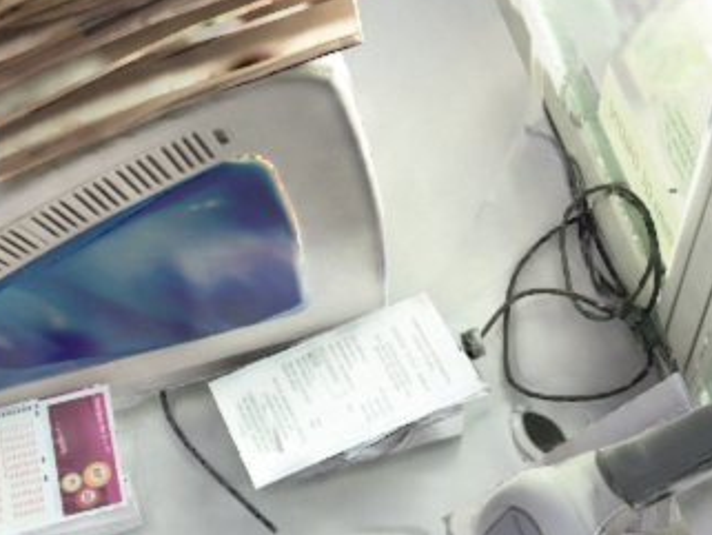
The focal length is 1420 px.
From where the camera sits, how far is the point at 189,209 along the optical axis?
0.778m

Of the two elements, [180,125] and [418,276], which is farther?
[418,276]

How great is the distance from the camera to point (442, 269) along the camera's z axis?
102.3cm

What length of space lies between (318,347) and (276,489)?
0.324 ft

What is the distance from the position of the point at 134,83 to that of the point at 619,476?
311 mm

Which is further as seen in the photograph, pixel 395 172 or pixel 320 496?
pixel 395 172

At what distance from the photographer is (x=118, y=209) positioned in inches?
30.05

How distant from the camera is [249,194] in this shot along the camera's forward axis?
782mm

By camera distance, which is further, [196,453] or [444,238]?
[444,238]

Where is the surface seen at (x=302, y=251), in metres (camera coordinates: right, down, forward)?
(-0.032, -0.009, 0.847)

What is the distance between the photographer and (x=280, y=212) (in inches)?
31.68

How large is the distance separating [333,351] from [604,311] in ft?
0.610

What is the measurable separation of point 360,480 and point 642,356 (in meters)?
0.215

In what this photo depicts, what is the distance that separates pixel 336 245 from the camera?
0.853m

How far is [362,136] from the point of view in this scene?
30.58 inches

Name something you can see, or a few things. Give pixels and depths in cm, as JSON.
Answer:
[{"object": "white paper slip", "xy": [407, 347], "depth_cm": 92.1}, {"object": "lottery form", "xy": [12, 469], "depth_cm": 87.0}]

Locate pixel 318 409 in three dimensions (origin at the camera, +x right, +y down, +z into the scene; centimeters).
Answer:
(-2.4, 9.0, 89.9)

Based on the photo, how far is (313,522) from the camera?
92.1 centimetres
